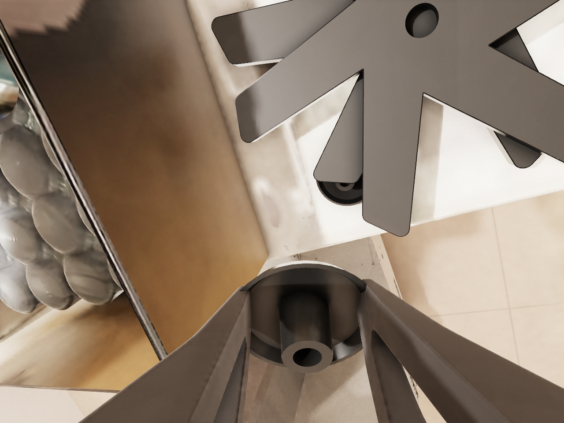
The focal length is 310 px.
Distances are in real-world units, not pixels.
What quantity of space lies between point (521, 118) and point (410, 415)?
17.0 cm

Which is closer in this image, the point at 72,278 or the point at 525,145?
the point at 525,145

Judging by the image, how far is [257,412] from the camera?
1.542 feet

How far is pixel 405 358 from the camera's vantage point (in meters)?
0.063

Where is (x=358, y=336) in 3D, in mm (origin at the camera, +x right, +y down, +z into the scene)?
(25, 41, 101)

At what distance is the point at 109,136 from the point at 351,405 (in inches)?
28.97

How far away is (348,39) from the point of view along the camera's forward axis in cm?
18.0

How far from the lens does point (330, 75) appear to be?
0.188 m

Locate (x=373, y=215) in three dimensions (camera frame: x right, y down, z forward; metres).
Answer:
(0.060, 0.003, 0.204)

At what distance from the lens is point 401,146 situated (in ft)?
0.617

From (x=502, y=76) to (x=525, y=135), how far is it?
0.114 feet

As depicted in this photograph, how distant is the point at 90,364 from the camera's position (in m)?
0.212

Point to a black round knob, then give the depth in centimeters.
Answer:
(326, 327), 8.8 centimeters

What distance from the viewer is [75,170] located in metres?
0.127

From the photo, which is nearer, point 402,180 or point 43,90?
point 43,90

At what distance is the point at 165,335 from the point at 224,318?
0.335 ft

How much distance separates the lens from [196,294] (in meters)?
0.181

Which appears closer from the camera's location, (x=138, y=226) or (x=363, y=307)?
(x=363, y=307)
